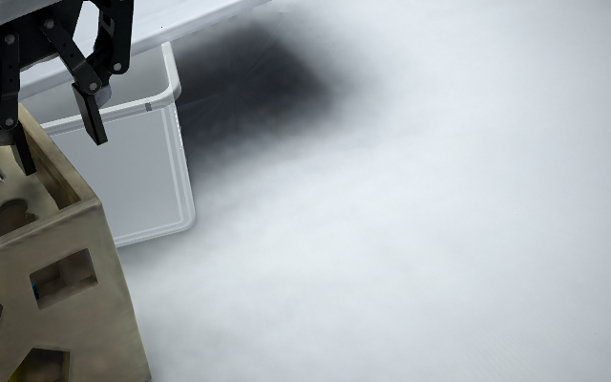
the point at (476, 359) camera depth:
1.25 meters
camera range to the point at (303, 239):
1.37 meters
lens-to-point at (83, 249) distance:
1.26 meters
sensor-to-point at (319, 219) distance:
1.39 meters
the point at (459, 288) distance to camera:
1.30 meters
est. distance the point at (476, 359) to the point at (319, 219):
0.19 meters
